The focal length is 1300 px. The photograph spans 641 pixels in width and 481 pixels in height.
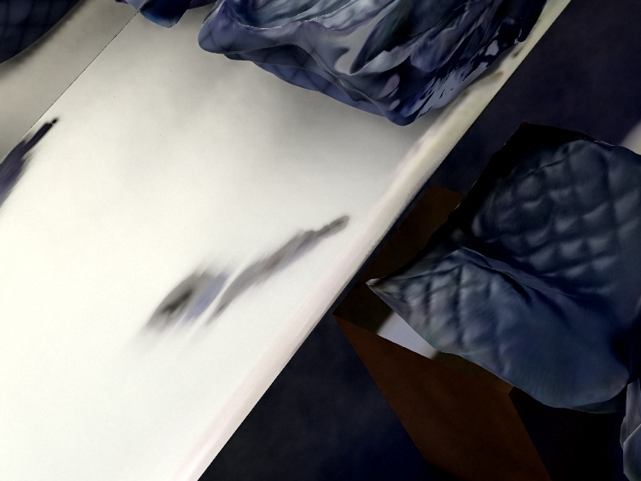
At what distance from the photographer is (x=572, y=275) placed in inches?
66.56

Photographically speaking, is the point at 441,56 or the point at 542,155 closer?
the point at 441,56

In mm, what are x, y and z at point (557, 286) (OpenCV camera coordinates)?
(305, 59, 1681)

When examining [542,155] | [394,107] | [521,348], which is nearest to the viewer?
[521,348]

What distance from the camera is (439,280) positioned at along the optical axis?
1712 mm

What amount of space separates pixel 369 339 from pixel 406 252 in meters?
0.153

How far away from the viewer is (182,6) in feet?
6.233

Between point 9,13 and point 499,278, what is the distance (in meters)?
1.002

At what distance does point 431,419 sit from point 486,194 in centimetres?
48.7

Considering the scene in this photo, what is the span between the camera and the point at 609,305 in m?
1.636

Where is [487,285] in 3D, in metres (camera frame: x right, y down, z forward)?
(0.213, 0.057, 1.662)

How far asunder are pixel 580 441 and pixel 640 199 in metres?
0.496

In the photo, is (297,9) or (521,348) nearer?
(521,348)

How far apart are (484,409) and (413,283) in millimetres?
314

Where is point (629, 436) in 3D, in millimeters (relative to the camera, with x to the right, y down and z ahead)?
(355, 225, 1503)

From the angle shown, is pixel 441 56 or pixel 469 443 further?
pixel 469 443

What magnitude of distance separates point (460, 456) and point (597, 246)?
637 millimetres

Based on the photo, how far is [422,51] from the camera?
166.5cm

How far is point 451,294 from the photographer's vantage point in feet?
5.499

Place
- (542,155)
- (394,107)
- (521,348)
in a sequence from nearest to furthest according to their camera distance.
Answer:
1. (521,348)
2. (394,107)
3. (542,155)

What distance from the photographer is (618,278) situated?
165.2 cm

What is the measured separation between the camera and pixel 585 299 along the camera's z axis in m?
1.654

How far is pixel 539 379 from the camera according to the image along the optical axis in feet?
5.133
